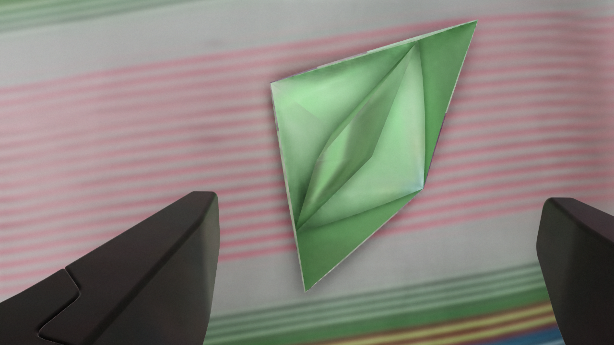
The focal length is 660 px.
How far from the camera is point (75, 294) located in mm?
69

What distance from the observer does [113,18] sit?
6.71 inches

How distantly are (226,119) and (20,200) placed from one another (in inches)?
2.27

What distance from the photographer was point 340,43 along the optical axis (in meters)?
0.172

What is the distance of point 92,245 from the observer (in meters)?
0.171

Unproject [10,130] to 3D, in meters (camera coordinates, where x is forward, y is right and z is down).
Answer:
(0.172, -0.077, -0.011)

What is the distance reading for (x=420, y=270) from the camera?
0.583 feet

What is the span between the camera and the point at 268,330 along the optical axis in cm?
17.6

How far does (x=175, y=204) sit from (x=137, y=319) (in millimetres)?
30

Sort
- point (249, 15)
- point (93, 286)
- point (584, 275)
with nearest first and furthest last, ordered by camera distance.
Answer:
point (93, 286), point (584, 275), point (249, 15)

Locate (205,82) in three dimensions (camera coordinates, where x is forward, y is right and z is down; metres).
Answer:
(0.171, -0.026, -0.023)

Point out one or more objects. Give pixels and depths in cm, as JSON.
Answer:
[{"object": "green paper boat", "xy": [381, 111], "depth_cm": 16.8}]

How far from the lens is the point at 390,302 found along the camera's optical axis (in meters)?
0.177

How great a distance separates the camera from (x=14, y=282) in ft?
0.564

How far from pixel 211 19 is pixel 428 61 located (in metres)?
0.057

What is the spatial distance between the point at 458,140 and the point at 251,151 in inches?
2.19

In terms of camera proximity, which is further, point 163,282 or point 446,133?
point 446,133

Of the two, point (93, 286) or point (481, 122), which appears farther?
point (481, 122)
